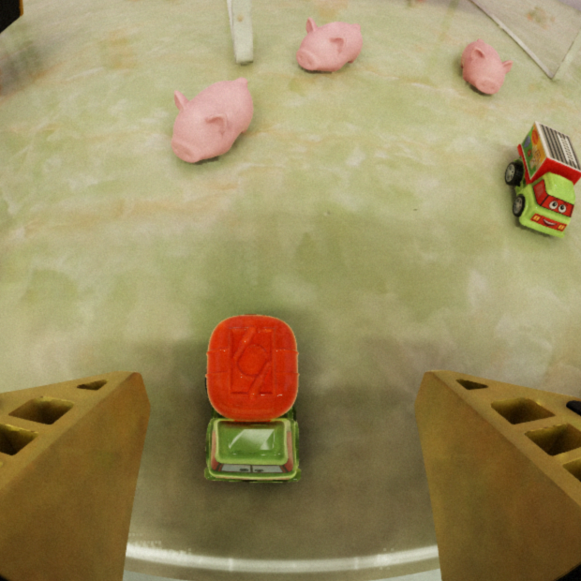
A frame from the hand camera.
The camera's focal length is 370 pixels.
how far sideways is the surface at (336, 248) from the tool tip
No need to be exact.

My estimate is 0.02 m right.

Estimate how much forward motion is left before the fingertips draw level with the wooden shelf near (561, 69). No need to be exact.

Approx. 0.22 m.

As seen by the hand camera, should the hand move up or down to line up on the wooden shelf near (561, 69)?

Shift up, then it points at the wooden shelf near (561, 69).

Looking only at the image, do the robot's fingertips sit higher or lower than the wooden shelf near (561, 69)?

The robot's fingertips are lower in the image.

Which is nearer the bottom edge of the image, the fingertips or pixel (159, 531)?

Pixel (159, 531) is nearer the bottom of the image than the fingertips.

